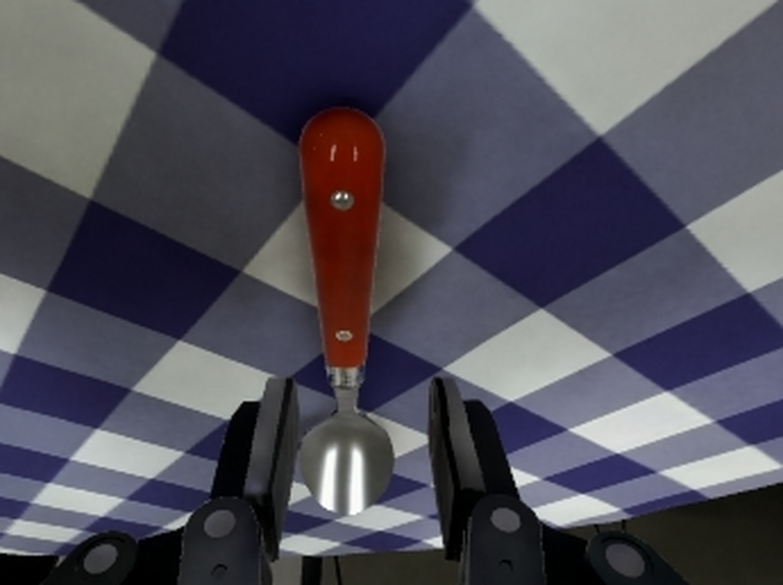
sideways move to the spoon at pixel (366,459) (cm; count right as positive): 0.2
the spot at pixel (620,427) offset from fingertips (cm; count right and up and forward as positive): (11.3, -6.8, 5.9)
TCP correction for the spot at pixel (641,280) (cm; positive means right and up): (8.0, 2.2)
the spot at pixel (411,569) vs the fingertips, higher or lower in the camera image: lower
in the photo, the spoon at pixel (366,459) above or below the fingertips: below
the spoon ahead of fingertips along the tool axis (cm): 5.6
